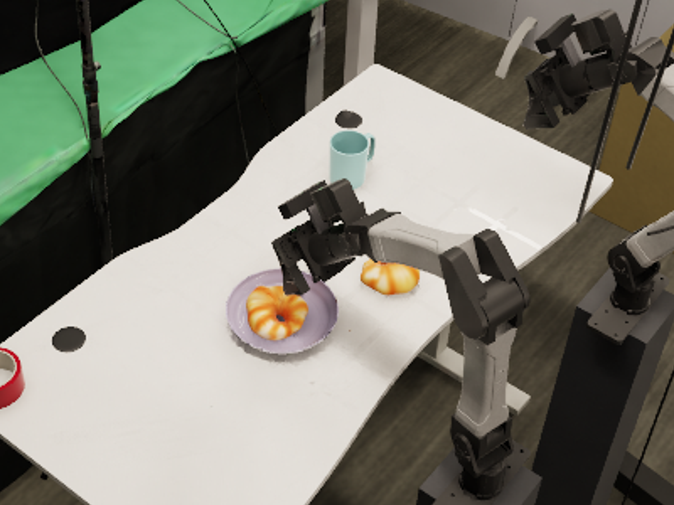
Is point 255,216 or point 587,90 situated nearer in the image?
point 587,90

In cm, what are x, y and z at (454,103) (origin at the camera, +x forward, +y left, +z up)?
(253.1, -25.2, 32.1)

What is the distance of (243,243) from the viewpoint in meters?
2.201

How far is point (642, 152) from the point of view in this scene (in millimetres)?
3106

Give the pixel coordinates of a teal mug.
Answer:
(353, 148)

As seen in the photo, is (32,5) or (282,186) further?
(32,5)

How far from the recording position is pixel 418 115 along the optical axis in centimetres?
249.7

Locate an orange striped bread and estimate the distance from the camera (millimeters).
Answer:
(277,303), 2045 millimeters

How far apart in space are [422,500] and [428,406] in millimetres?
977

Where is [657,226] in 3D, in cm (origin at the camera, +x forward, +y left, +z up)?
(196.5, -53.4, 4.4)

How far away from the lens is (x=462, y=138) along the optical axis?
8.029 feet

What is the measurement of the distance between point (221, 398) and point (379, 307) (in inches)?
13.50

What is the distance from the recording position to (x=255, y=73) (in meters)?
2.634

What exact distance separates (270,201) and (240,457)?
601mm

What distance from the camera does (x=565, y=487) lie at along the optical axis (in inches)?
96.47

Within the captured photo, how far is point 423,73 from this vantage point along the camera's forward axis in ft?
12.388

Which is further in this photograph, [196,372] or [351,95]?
[351,95]

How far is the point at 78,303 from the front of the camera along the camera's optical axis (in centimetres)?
207.6

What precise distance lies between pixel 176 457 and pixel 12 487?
0.914 meters
